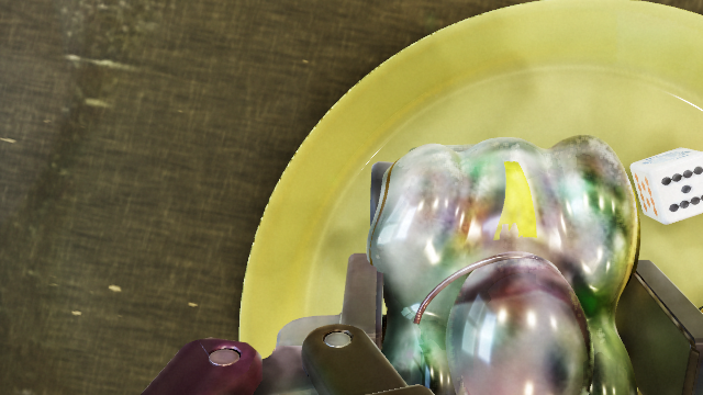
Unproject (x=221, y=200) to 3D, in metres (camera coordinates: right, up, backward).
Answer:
(-0.039, -0.001, -0.217)

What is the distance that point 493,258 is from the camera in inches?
5.44

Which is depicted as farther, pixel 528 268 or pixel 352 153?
pixel 352 153

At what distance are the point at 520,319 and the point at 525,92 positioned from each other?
0.10 meters

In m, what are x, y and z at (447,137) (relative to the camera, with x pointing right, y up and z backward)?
(0.028, 0.018, -0.209)

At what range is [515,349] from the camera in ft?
0.42

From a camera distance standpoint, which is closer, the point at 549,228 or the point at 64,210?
the point at 549,228

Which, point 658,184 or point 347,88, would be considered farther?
point 347,88

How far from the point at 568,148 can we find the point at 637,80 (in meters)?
0.07

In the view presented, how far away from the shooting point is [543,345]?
0.425 ft

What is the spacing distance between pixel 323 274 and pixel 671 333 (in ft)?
0.34

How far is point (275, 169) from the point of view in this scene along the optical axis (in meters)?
0.22

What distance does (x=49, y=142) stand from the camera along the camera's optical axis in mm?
217

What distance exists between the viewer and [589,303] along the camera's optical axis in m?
0.15

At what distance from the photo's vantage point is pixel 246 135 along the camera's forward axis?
8.48 inches

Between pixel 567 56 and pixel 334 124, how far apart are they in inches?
2.73

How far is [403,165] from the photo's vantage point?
0.15 meters
